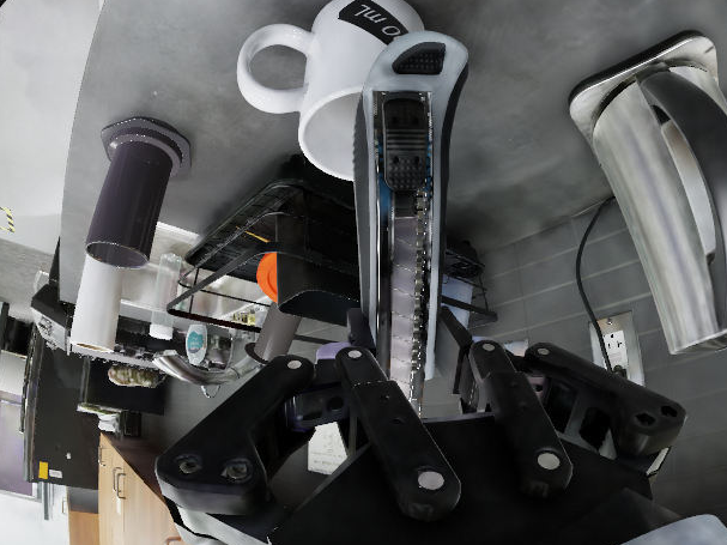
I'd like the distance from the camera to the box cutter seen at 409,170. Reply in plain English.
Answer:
Roughly 134 mm from the viewpoint.
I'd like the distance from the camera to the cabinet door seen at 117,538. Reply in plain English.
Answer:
Roughly 1190 mm from the viewpoint.
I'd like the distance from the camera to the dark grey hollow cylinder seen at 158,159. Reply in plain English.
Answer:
Roughly 325 mm from the viewpoint.
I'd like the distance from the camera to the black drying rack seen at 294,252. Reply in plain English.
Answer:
Roughly 321 mm from the viewpoint.
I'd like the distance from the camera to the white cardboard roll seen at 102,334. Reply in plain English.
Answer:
Roughly 355 mm from the viewpoint.
